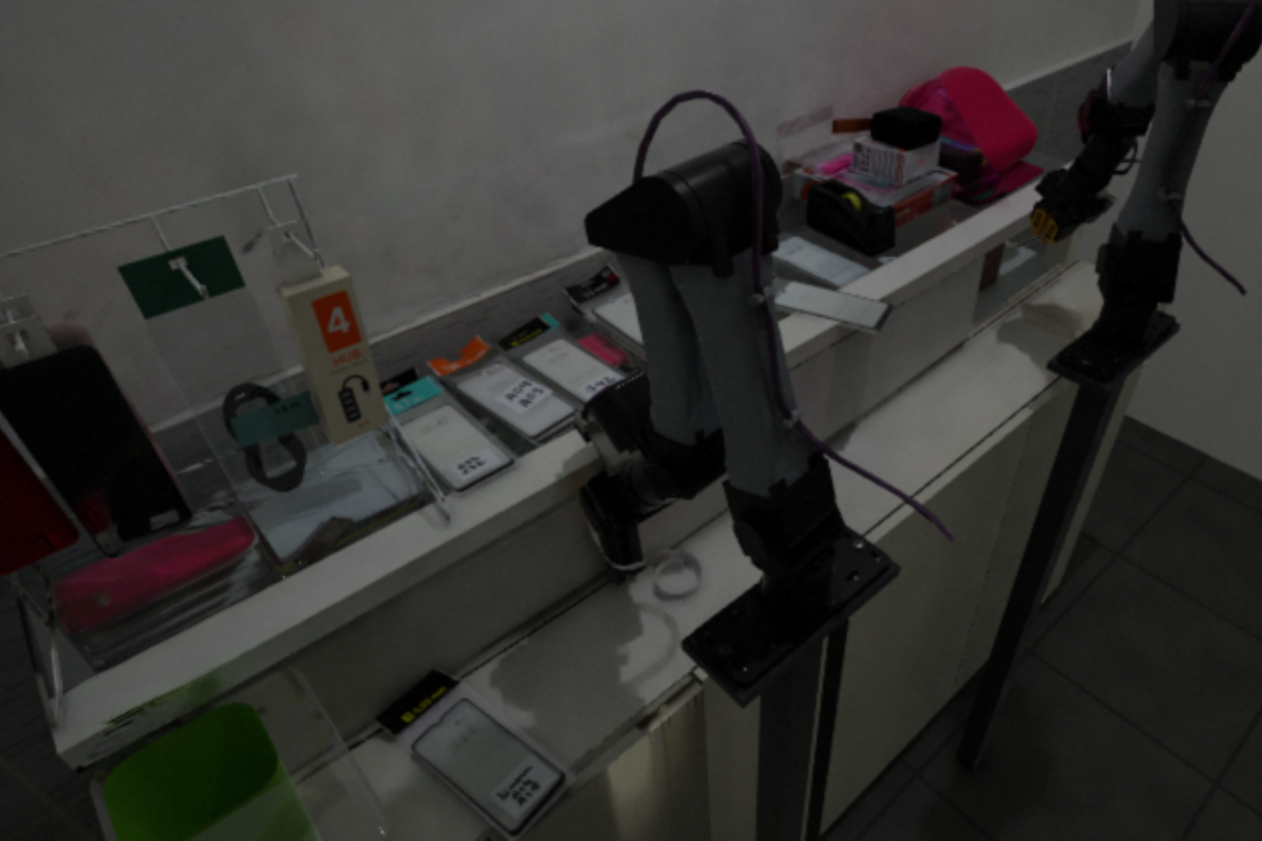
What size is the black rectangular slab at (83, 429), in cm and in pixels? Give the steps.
True span ≈ 22.0 cm
Endpoints: (7, 323), (160, 537)
Span in pixels = √((160 − 7)² + (537 − 323)²) = 263 px
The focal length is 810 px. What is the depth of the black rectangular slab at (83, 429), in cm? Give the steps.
Distance = focal length × true span / span in pixels = 810 × 22.0 / 263 = 67.8 cm
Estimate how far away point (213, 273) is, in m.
0.696
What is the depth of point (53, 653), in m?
0.707
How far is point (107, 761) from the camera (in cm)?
68.2
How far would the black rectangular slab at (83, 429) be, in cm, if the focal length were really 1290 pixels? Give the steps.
Distance = focal length × true span / span in pixels = 1290 × 22.0 / 263 = 107.9 cm
